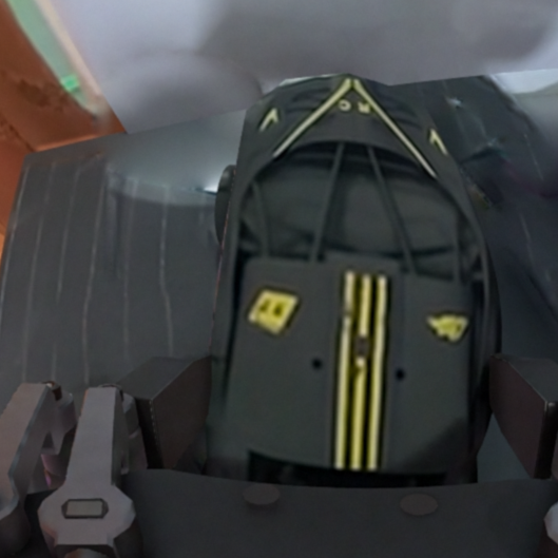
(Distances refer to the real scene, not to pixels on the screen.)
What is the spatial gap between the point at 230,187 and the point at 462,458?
0.117m

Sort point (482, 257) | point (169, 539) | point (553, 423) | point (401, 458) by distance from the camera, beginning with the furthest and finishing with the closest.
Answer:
point (482, 257)
point (401, 458)
point (553, 423)
point (169, 539)

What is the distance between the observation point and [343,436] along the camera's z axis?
0.106 metres

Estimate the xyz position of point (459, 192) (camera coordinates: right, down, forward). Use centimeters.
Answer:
(6.1, -2.8, 14.0)

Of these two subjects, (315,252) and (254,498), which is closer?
(254,498)

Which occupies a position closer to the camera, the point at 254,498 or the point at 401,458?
the point at 254,498

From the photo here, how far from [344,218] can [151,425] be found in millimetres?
77

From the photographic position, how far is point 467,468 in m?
0.109

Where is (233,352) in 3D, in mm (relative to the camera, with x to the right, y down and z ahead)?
(-13, 21, 125)

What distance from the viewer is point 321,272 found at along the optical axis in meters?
0.118

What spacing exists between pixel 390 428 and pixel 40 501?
0.080 metres

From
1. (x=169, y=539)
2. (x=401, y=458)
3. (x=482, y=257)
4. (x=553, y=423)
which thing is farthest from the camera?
(x=482, y=257)

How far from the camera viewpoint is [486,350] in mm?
116

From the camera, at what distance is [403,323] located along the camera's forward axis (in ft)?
0.359

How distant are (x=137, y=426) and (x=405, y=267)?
0.077 meters

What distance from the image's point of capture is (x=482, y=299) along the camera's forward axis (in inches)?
4.60

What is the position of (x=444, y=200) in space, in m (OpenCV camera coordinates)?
(0.053, -0.024, 0.135)

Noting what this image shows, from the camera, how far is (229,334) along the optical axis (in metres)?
0.127

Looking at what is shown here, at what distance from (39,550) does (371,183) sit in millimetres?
129

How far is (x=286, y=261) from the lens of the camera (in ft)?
0.404

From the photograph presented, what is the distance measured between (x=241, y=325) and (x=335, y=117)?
9.1cm

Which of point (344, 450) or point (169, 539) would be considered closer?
point (169, 539)

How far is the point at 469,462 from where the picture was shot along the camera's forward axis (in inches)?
4.33
